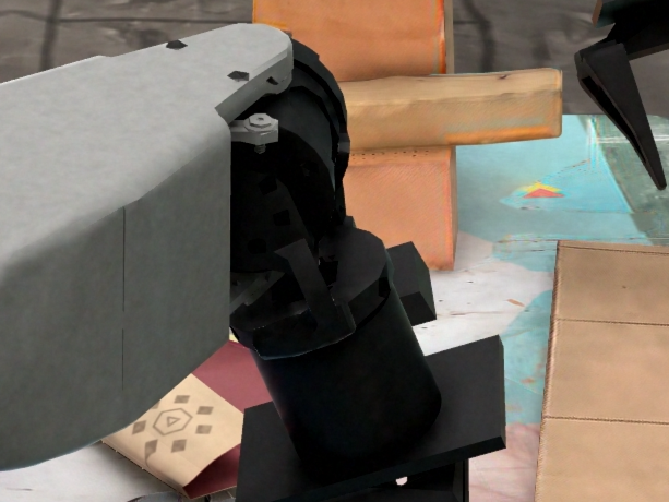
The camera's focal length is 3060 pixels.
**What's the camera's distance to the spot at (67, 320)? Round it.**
95cm or so.

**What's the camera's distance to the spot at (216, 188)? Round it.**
100cm or so.

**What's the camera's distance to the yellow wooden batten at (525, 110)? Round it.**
167cm or so.

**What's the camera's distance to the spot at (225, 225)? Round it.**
101cm or so.

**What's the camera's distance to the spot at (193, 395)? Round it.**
146cm or so.

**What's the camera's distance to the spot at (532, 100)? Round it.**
166cm or so.

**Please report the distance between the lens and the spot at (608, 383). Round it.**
The spot at (608, 383) sits about 152cm away.

